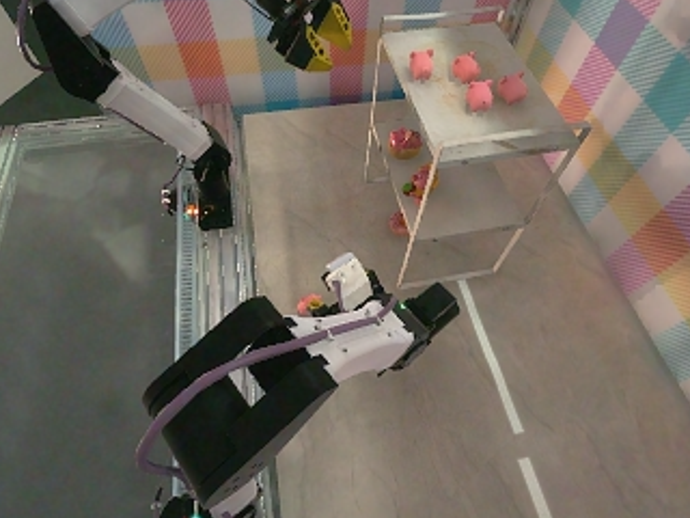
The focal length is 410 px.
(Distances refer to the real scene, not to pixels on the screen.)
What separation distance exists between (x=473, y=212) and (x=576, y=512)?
19.34 inches

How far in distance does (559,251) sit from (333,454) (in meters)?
0.614

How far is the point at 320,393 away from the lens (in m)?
0.263

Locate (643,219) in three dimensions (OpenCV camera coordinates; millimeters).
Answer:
(546, -70, 767)

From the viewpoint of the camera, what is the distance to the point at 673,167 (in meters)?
0.701

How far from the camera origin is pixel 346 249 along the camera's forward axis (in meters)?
0.852

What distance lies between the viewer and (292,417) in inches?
10.21

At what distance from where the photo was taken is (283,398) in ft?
0.868

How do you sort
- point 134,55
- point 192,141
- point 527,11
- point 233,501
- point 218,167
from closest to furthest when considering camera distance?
point 233,501
point 192,141
point 218,167
point 134,55
point 527,11

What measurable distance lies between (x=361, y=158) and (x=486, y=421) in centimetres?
63.5

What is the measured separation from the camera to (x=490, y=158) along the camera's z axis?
1.776 feet

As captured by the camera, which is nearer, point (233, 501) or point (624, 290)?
point (233, 501)

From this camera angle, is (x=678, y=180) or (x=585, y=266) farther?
(x=585, y=266)

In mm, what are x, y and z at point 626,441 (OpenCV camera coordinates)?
(459, 302, 665)

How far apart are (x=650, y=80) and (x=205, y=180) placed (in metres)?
0.818

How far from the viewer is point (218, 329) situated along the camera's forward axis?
0.955 feet

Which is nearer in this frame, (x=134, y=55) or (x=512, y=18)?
(x=134, y=55)

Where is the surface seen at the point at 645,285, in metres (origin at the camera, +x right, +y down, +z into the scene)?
(0.561, 0.054, 0.775)

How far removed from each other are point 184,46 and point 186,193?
33.7cm

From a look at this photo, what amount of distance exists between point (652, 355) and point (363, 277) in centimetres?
57.7

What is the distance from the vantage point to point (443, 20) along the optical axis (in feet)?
3.358

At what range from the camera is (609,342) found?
0.760m

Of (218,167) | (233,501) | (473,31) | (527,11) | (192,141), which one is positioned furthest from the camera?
(527,11)
